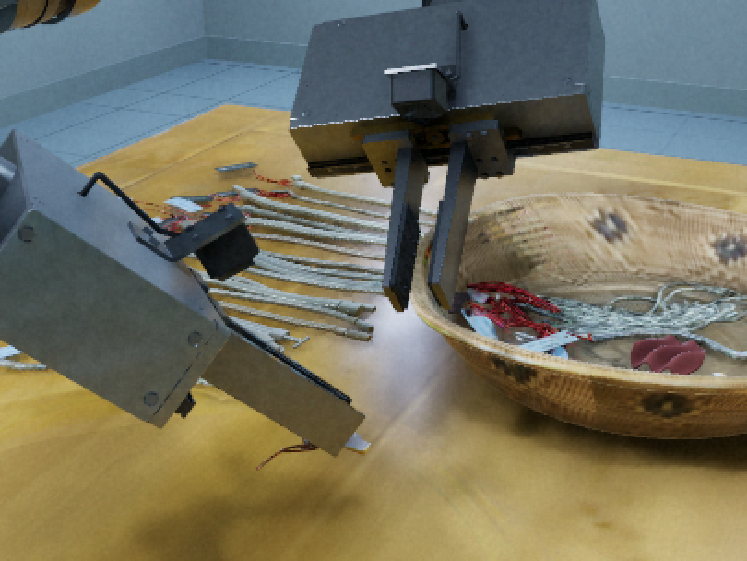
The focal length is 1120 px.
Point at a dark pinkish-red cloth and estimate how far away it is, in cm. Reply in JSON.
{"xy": [685, 362], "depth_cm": 65.7}
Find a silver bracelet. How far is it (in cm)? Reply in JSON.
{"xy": [238, 189], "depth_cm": 95.3}
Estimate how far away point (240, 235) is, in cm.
46.5
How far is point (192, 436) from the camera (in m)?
0.596
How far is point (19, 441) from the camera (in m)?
0.588
